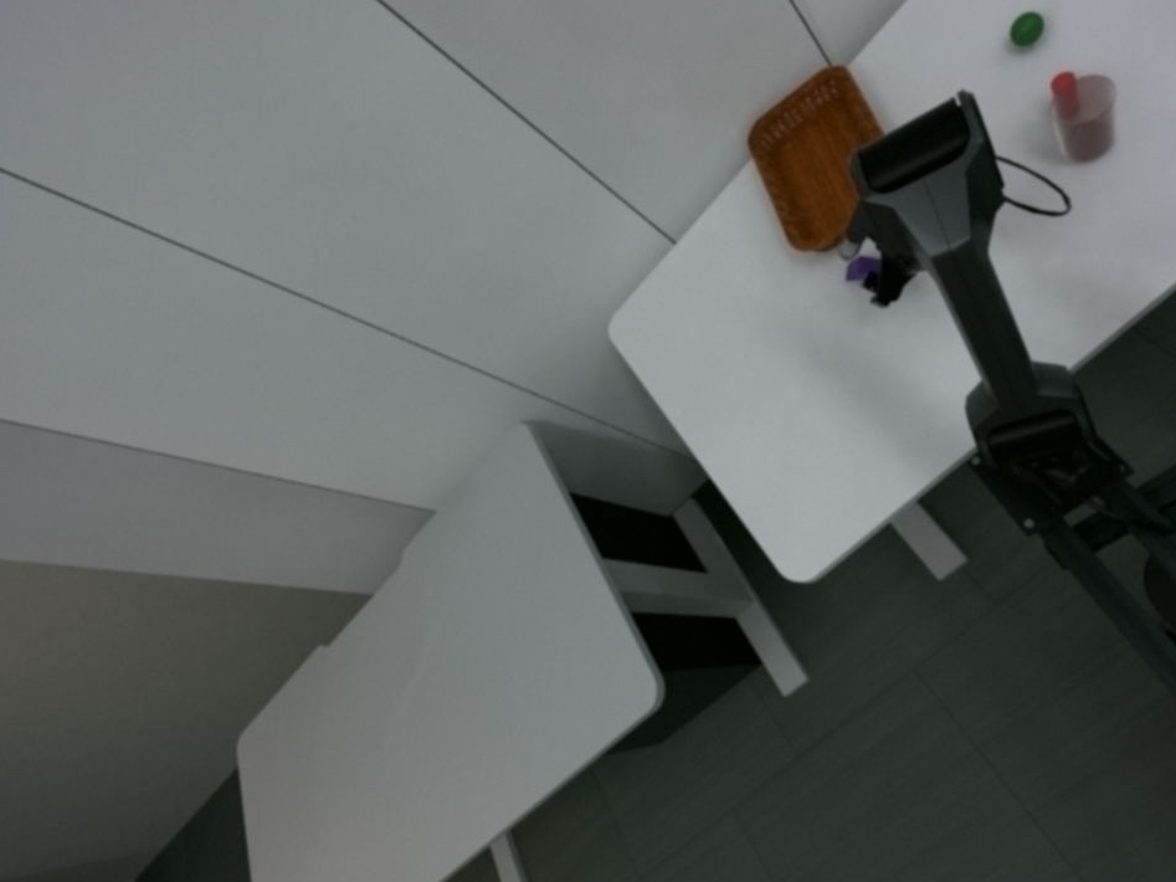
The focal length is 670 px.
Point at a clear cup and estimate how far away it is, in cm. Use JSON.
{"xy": [1090, 118], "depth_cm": 87.1}
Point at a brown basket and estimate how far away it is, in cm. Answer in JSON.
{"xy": [823, 219], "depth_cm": 108.6}
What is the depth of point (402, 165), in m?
0.97
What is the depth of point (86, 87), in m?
0.77
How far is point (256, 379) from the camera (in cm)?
111.7
